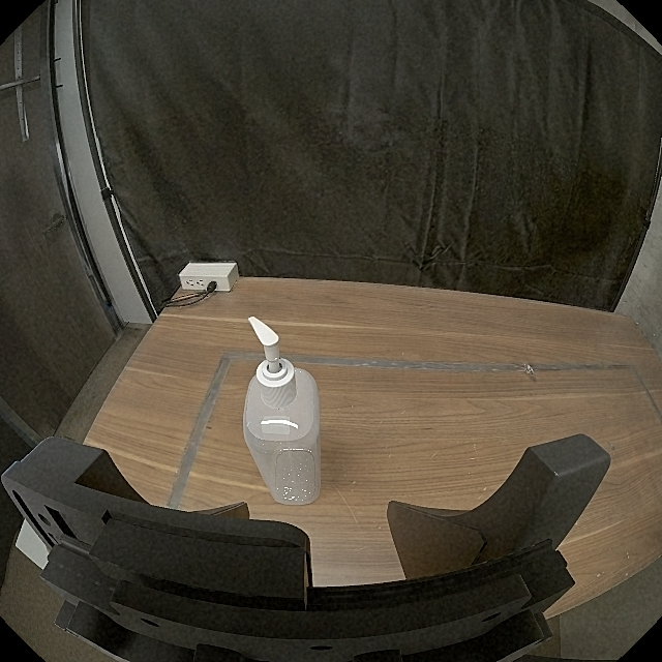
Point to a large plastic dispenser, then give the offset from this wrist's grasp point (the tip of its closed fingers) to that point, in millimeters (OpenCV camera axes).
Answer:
(295, 479), offset (-29, 56, 140)

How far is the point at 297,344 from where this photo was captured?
0.575 meters

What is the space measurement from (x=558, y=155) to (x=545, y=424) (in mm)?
606

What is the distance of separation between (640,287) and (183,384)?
54.40 inches

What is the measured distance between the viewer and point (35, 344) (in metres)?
1.077

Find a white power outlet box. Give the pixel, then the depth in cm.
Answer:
[210,275], 67.2 cm

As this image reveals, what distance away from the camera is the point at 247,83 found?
1.419 ft

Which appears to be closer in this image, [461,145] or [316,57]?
[316,57]

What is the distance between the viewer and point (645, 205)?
49.9 centimetres

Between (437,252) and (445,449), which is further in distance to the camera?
(437,252)

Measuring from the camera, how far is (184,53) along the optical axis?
0.369 m

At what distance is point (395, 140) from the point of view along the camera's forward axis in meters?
0.517

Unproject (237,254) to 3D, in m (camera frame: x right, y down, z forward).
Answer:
(-0.236, -0.192, 0.720)

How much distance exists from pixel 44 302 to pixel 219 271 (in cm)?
139.8

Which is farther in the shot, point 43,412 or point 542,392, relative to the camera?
point 43,412

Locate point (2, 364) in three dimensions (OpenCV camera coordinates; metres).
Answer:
(-1.624, 0.166, 0.838)

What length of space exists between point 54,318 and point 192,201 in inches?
56.73

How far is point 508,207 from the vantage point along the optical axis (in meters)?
0.582

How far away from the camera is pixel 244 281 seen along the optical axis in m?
0.737
